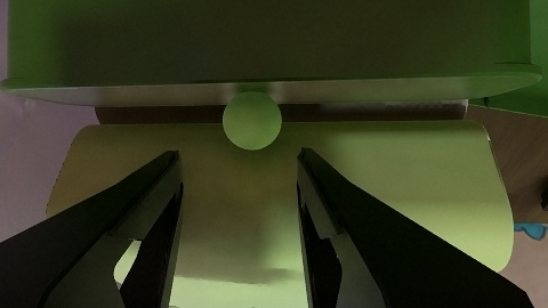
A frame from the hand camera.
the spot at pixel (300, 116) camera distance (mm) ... 193
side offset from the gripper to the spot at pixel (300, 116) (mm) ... right 27
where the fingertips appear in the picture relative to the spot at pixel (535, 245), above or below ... above
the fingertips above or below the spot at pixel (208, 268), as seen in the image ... above
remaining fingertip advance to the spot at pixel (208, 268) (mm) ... 15
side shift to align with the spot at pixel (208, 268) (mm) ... left 20
